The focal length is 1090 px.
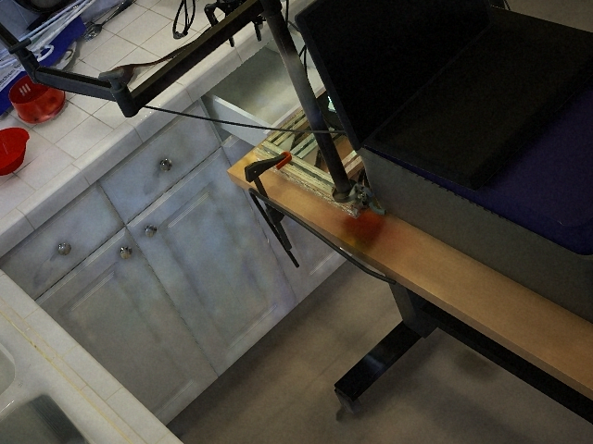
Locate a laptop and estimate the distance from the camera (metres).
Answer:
(467,55), 1.898 metres

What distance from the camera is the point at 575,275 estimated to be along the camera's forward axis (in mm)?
1653

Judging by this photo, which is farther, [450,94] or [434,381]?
[434,381]

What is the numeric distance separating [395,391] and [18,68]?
125.8 centimetres

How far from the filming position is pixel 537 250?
1692mm

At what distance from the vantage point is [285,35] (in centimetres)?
179.8

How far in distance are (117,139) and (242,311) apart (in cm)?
69.1

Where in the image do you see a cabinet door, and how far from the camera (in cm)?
(215, 292), 282.8 cm

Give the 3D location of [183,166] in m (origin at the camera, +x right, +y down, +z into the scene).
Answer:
(-0.268, -0.133, 2.597)

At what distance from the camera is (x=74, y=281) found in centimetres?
252.2

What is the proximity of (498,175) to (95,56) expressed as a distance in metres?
1.328

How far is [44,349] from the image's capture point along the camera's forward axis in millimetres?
2040

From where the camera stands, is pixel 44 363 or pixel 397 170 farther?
pixel 44 363

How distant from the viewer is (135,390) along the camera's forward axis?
2.781 metres

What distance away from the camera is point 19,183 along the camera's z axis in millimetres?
2438

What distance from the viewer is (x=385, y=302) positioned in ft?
10.122

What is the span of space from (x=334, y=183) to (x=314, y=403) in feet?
3.455

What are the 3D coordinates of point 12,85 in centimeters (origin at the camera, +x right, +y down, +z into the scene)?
(-68.7, -33.0, 264.0)

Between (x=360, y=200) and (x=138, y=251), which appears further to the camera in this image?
(x=138, y=251)
